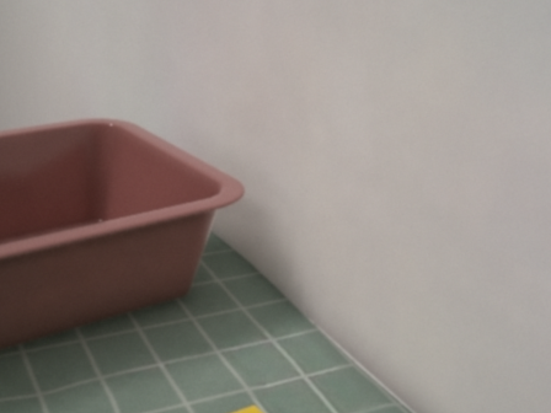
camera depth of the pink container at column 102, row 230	517 mm
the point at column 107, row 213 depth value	726 mm
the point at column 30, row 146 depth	696 mm
